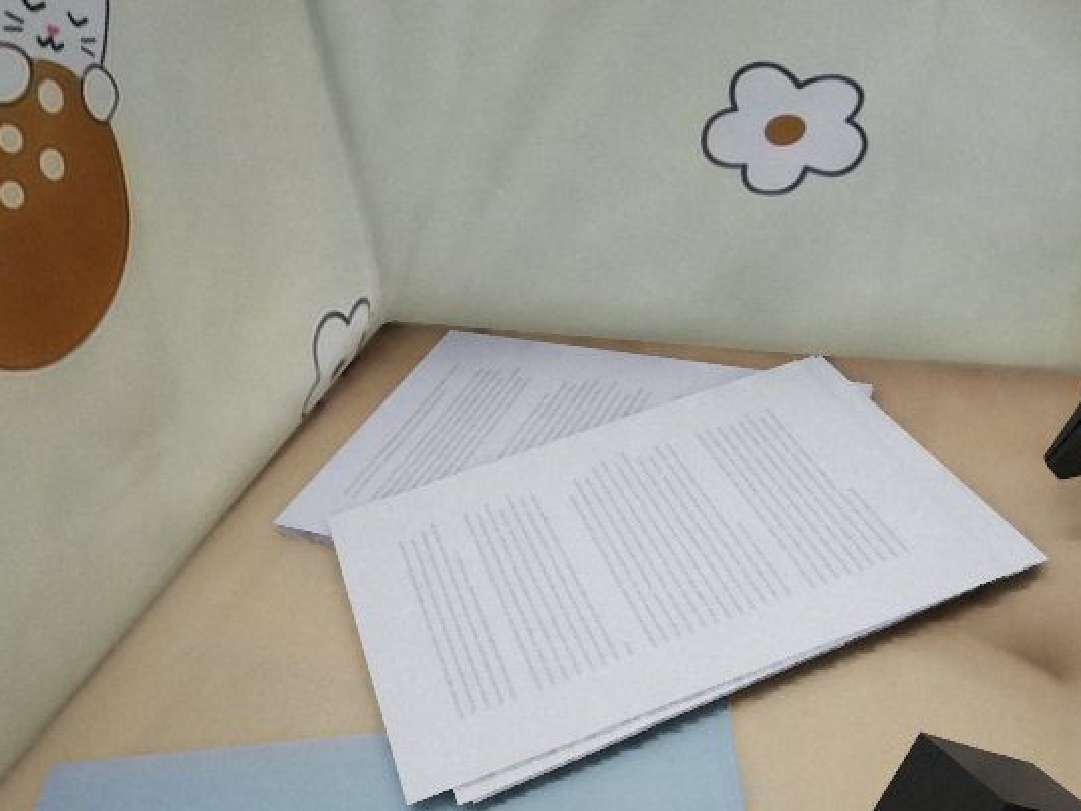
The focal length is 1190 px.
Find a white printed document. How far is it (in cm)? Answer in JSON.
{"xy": [806, 530], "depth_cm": 60.8}
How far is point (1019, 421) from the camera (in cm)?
67.5
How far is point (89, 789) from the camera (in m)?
0.56
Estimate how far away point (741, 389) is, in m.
0.71
